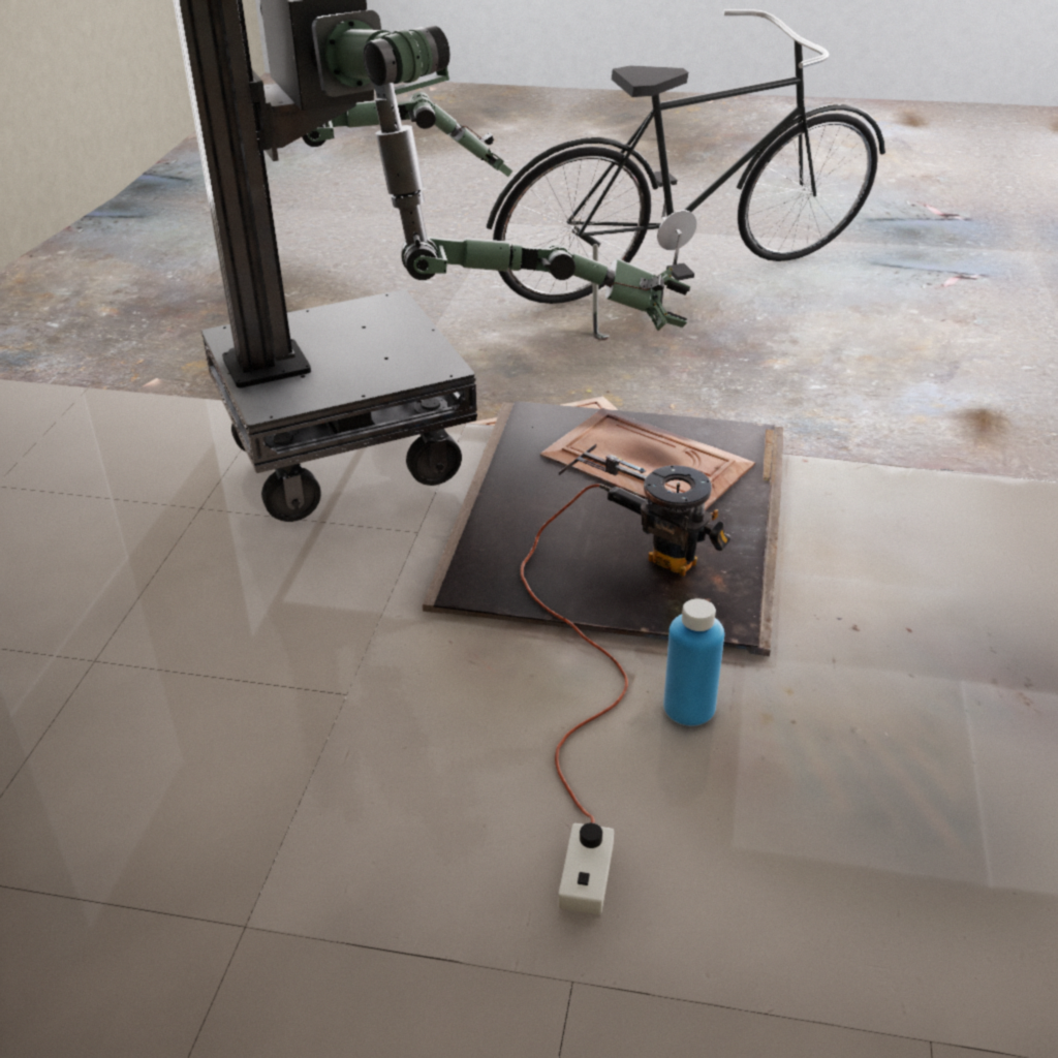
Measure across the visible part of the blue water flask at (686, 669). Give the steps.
Real size ~ 11.0 cm
Edge pixels: (666, 668), (719, 673)
Apparent size = sqrt((719 - 666)**2 + (673 - 668)**2) = 53 px
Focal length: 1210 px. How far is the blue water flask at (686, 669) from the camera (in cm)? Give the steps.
Depth = focal length * real size / apparent size = 1210 * 11.0 / 53 = 251.1 cm
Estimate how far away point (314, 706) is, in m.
2.63
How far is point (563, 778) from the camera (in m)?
2.44
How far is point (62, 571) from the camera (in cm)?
300.8
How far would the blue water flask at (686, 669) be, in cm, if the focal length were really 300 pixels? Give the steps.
Depth = focal length * real size / apparent size = 300 * 11.0 / 53 = 62.3 cm
